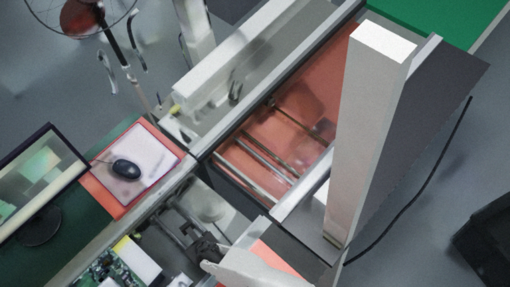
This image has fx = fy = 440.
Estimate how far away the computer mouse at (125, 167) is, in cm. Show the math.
Actual size: about 10.7 cm
Endpoints: (114, 162), (140, 175)
Size in the image = sqrt((140 - 114)^2 + (175 - 162)^2) = 29 px
Distance from the camera = focal length * actual size / size in the image = 440 * 10.7 / 29 = 162.3 cm
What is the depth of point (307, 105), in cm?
189.9
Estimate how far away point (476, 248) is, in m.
2.109
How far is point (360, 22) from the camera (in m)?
2.759
